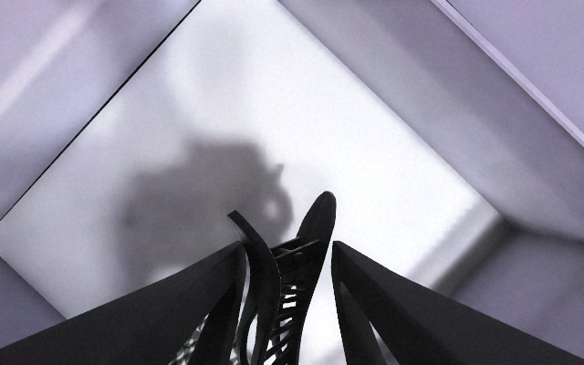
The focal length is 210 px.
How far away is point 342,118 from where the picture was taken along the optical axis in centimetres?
11.5

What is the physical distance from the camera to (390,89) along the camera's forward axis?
4.05 inches

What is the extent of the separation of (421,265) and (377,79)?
10.5 cm

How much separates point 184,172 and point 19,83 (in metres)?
0.069

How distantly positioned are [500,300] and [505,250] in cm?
2.9

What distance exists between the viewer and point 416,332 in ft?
0.093

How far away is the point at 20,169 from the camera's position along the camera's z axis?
0.109m

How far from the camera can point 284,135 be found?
0.381 ft

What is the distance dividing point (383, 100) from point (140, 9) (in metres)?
0.128

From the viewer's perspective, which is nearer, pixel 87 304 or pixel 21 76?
pixel 21 76

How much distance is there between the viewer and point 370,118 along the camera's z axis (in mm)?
115

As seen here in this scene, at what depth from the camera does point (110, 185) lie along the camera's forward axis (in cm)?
11.9

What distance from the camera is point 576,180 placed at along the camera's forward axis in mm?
70

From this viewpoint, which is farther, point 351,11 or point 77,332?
point 351,11

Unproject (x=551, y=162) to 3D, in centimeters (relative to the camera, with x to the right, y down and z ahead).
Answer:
(8.9, -0.7, 7.1)

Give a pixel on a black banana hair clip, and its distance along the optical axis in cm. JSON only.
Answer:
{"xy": [303, 268], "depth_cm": 7.1}

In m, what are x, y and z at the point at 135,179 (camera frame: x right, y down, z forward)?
(-0.090, -0.002, 0.118)

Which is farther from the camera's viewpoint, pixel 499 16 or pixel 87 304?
pixel 87 304
